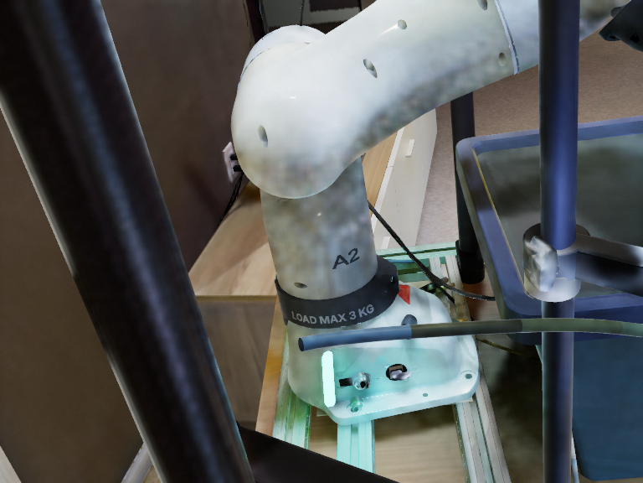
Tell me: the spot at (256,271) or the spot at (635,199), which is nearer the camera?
Going with the spot at (635,199).

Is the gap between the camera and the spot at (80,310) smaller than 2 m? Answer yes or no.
yes

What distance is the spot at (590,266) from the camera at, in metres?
I'd estimate 0.439 m.

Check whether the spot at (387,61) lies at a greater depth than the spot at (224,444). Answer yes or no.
yes

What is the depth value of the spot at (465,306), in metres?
0.879 m or so.

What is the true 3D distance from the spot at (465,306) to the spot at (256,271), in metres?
Best guess: 0.746 m.

